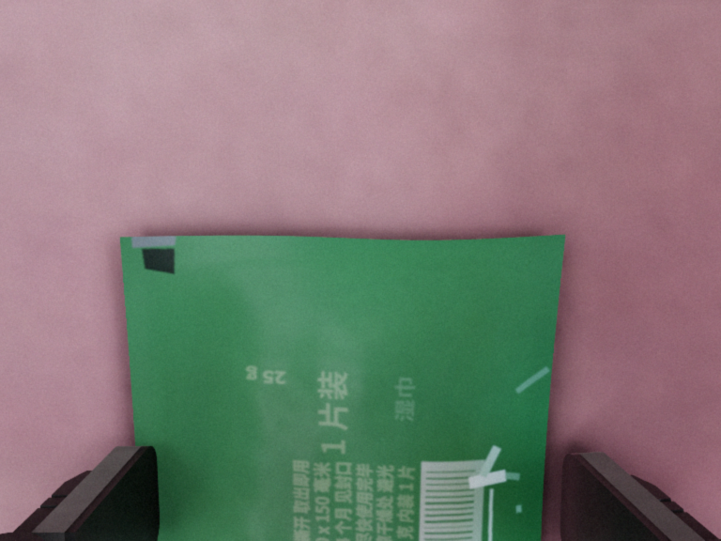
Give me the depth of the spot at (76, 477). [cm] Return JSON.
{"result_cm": 13.4}
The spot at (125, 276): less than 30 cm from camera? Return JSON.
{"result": true}
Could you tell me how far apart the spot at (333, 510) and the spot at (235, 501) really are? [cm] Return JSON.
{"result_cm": 2.0}
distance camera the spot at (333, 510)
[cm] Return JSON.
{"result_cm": 13.6}
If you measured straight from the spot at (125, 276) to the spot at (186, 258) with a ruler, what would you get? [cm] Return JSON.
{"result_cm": 1.3}
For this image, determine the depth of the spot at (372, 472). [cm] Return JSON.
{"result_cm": 13.3}
